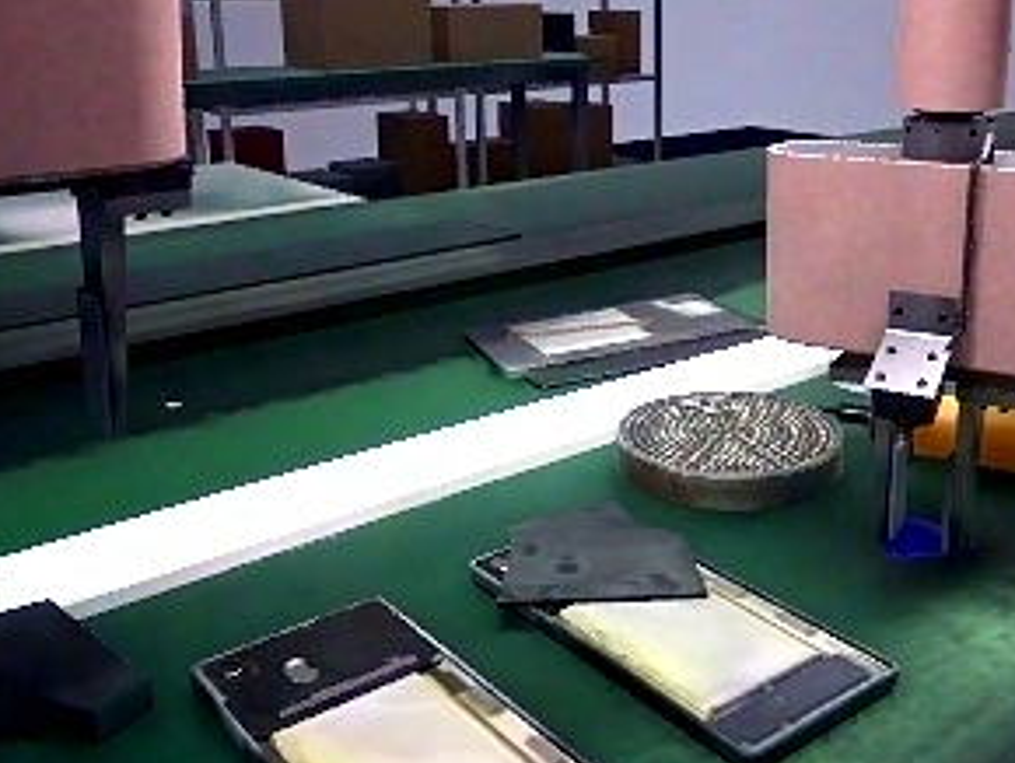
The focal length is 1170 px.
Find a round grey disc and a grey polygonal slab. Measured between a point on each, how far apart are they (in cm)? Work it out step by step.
Round grey disc: pixel (687, 449), depth ≈ 57.3 cm
Grey polygonal slab: pixel (607, 547), depth ≈ 49.0 cm
Difference in the image plane ≈ 4.8 cm
Depth difference = 57.3 - 49.0 = 8.3 cm
Total distance = √(difference in the image plane² + depth difference²) = √(4.8² + 8.3²) = 9.6 cm
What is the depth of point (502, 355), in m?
0.774
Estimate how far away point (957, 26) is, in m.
0.443
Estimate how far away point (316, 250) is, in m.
1.055
